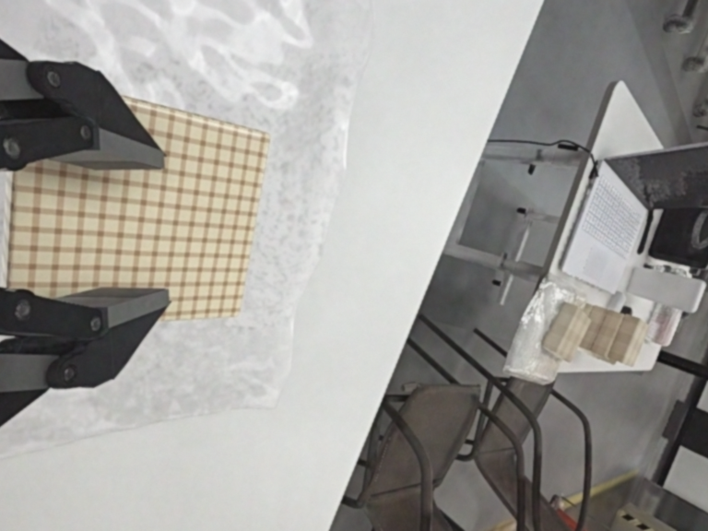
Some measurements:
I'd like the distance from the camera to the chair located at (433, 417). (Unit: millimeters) Its depth is about 1220 millimeters.
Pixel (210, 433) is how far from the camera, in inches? It's 11.3 inches away.
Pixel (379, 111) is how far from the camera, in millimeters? It's 305 millimeters away.
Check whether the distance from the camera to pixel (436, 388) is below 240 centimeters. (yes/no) yes
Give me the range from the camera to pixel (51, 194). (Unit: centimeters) Pixel (51, 194) sits about 16.1 centimeters away.
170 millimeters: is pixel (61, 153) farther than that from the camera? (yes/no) no
